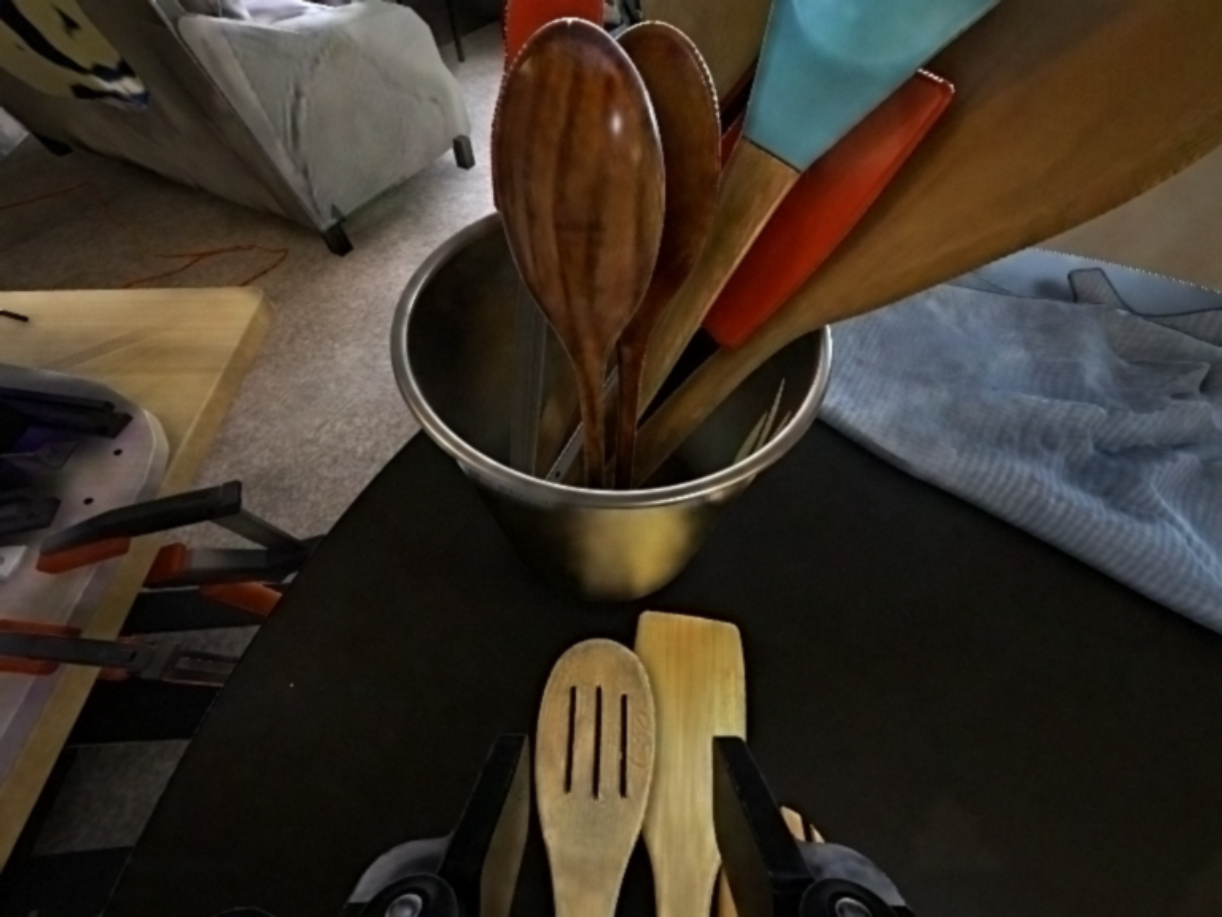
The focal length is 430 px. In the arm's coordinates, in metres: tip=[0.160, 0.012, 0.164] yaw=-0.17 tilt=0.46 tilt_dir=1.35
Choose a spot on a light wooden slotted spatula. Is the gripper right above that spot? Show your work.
Light wooden slotted spatula: pixel (575, 833)
Spot straight below the gripper: (608, 745)
Gap right in the image: about -0.015 m
Gap up in the image: about -0.033 m
Image right, in the arm's axes = (cos(yaw), sin(yaw)) = (cos(-0.17), sin(-0.17)) = (0.986, -0.169)
Image up, in the arm's axes = (-sin(yaw), cos(yaw)) = (0.169, 0.986)
Move = gap right * image right + gap up * image up = -0.015 * (0.986, -0.169) + (-0.033) * (0.169, 0.986) = (-0.020, -0.030) m
Goal = tip + move = (0.160, 0.012) + (-0.020, -0.030) = (0.140, -0.018) m
Distance to move = sqrt((-0.020)^2 + (-0.030)^2) = 0.036 m
Lined up (within 0.02 m)? 0.036 >= 0.02, so no
